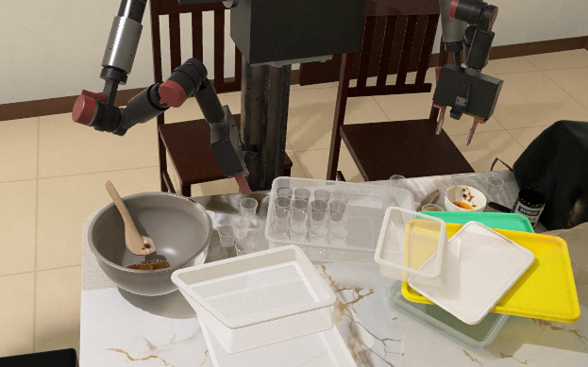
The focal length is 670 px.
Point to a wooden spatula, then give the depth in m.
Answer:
[133,239], 1.458 m

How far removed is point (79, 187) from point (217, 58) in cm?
92.5

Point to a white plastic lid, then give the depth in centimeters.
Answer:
[479,269], 141.4 centimeters

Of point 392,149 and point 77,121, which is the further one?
point 392,149

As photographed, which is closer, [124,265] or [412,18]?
[124,265]

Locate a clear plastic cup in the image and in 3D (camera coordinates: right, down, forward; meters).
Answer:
(243, 225), at (-0.122, 0.100, 1.613)

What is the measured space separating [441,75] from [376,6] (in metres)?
0.986

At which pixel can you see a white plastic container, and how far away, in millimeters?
(233,312), 1317 millimeters

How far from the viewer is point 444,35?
5.644 ft

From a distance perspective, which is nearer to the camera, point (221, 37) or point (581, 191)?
point (581, 191)

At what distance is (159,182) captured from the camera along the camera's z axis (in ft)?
10.031

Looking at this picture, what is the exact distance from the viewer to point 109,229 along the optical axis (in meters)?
1.476

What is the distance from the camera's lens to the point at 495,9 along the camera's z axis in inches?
58.37

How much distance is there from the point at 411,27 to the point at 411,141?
43.8cm

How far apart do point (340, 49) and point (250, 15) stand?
26.4 cm

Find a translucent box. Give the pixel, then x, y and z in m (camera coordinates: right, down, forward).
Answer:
(401, 250), at (0.230, 0.143, 1.439)

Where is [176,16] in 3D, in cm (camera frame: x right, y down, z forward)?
(-42.3, -60.0, 241.3)

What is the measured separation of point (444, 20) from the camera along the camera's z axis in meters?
1.702

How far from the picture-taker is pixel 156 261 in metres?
1.464

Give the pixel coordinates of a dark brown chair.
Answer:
(407, 138)

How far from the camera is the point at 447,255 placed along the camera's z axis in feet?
4.732

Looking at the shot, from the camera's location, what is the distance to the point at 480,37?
1.506 m

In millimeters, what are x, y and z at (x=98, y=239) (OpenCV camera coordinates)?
(-418, 119, 1437)
